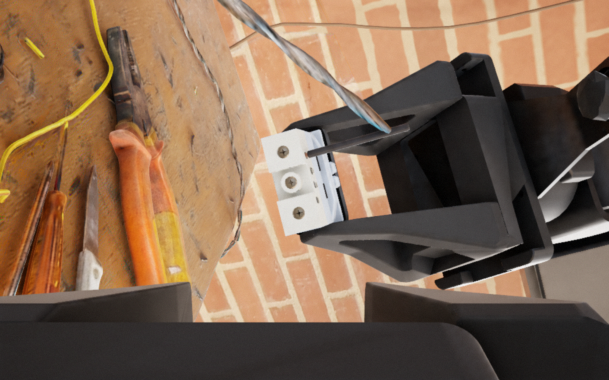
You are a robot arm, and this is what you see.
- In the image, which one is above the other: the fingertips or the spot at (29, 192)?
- the spot at (29, 192)
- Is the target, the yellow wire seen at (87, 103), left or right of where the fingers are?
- left
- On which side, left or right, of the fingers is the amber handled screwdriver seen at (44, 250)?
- left
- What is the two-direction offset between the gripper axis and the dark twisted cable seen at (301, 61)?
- right 0.005 metres, up 0.055 metres
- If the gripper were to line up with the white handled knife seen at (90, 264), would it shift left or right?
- left
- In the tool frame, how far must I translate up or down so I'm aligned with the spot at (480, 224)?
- down 0.013 metres
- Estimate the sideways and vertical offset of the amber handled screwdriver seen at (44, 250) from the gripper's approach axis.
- left 0.135 metres, down 0.053 metres
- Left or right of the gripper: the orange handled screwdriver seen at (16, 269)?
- left
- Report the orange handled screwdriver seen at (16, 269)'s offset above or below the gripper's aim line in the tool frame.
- down 0.054 metres
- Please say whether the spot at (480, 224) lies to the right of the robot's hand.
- yes
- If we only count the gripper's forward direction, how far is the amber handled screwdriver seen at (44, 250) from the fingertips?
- 0.182 metres
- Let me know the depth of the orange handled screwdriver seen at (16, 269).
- 0.318 metres
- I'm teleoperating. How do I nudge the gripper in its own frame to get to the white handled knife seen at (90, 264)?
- left 0.125 metres, down 0.077 metres, forward 0.221 metres
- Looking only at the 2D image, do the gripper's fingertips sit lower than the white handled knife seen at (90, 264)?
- yes
